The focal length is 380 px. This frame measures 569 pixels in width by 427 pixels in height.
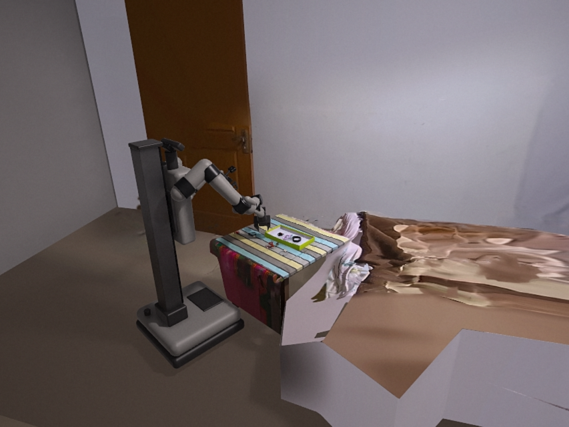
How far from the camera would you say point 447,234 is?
2.441 meters

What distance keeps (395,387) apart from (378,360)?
13.2 centimetres

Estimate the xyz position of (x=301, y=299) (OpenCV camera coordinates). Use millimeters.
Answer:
(92, 470, 2081)

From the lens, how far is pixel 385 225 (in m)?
2.548

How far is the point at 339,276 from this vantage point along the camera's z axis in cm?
216.4

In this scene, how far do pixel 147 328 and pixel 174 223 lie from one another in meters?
0.695

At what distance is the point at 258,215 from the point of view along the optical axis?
227.9 cm

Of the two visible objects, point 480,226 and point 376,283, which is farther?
point 480,226

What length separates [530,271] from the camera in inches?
80.69

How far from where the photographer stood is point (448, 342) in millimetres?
1553

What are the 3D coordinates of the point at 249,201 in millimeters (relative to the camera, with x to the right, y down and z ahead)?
(-182, -63, 1943)

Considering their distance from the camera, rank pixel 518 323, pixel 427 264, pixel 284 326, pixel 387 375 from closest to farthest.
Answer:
pixel 387 375
pixel 518 323
pixel 284 326
pixel 427 264

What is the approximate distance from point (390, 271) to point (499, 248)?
73.2cm

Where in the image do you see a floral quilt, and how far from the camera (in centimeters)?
[335,281], 215.3 centimeters

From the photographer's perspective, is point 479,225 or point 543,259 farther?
point 479,225

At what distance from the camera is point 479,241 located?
2.357 metres

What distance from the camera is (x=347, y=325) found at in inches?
68.66

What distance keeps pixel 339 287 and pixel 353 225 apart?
1.915ft

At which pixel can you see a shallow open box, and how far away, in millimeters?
(305,241), 2381 millimeters
